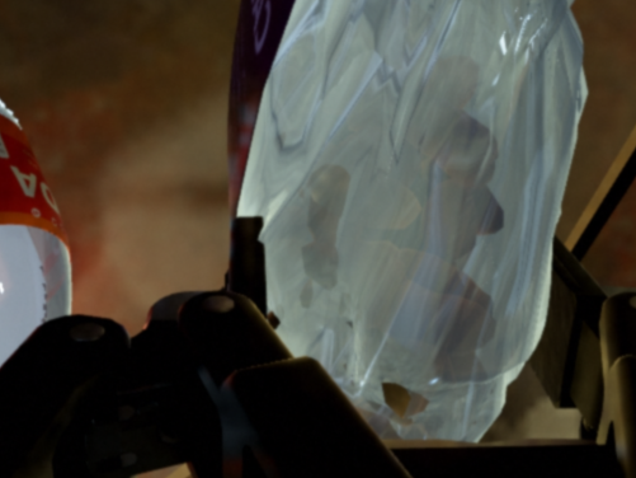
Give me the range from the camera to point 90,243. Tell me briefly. From the viewpoint of this photo, point 90,243 is 0.344 metres away.
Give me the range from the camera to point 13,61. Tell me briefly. From the viewpoint of this photo, point 13,61 is 0.397 metres away.
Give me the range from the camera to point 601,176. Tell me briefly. From the viewpoint of this photo, point 601,176 is 0.357 metres away.
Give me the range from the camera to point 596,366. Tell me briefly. From the viewpoint of this photo, point 596,366 is 0.129 metres away.
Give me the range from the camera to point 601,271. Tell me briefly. From the viewpoint of this photo, point 601,271 is 0.381 metres away.
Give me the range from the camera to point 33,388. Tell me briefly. From the viewpoint of this photo, point 33,388 is 0.100 metres away.
